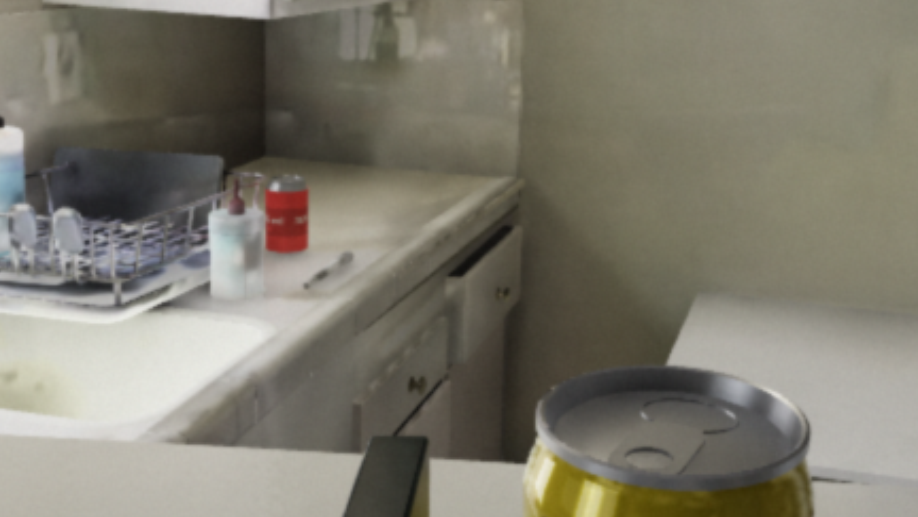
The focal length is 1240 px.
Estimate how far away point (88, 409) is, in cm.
168.8
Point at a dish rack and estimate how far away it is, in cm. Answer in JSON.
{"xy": [18, 281], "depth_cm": 169.9}
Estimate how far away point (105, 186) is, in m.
1.926
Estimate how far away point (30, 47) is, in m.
1.889
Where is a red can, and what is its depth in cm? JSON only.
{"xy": [287, 215], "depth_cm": 191.7}
